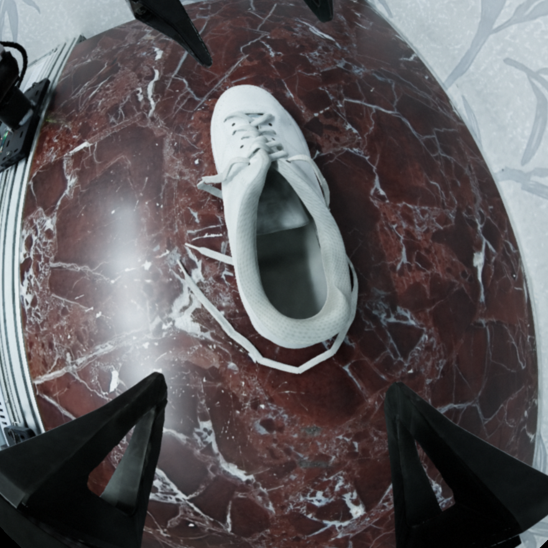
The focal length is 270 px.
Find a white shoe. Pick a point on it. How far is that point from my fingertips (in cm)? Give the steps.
Where the fingertips would meet: pixel (275, 397), depth: about 9.4 cm
White shoe: pixel (282, 225), depth: about 19.0 cm
Forward = object depth - fingertip depth = 19.0 - 9.4 = 9.6 cm
Right of the fingertips: about 0.3 cm
Down from the fingertips: about -8.0 cm
Total distance = sqrt(forward^2 + right^2 + down^2) = sqrt(9.6^2 + 0.3^2 + (-8.0)^2) = 12.5 cm
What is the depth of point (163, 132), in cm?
28.4
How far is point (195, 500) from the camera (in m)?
0.202
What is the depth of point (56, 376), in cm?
21.9
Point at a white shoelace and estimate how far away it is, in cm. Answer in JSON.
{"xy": [199, 295], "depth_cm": 24.5}
